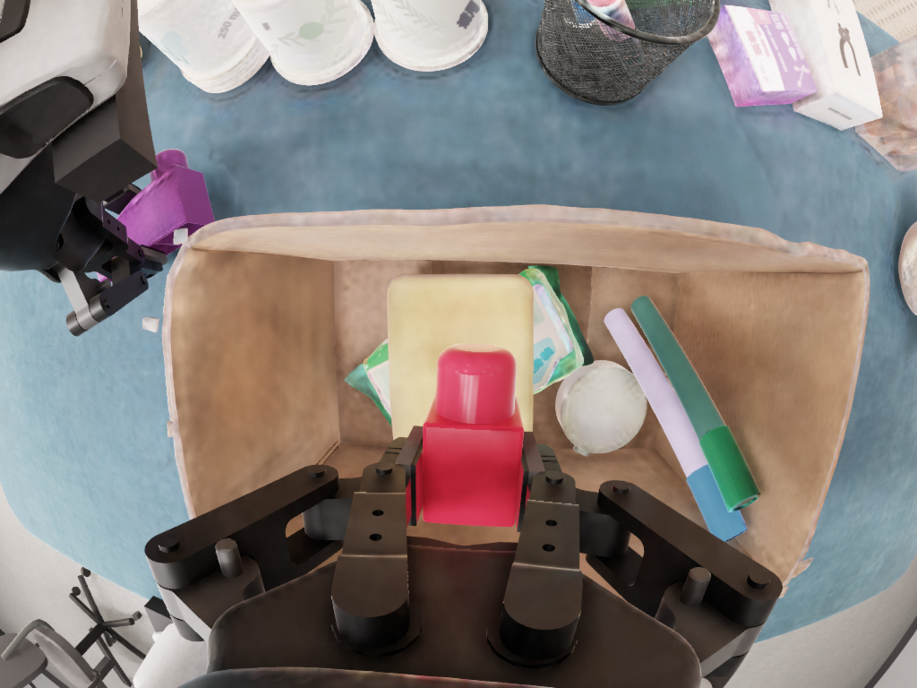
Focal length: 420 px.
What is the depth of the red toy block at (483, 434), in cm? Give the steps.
Physical size ≈ 3.1 cm
Edge pixels: (422, 434), (523, 434)
Size in the image = 523 − 422 = 101 px
Distance = focal length × physical size ÷ size in the image = 420 × 3.1 ÷ 101 = 12.9 cm
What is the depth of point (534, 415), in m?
0.263
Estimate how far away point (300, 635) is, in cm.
5.2
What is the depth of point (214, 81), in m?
0.213
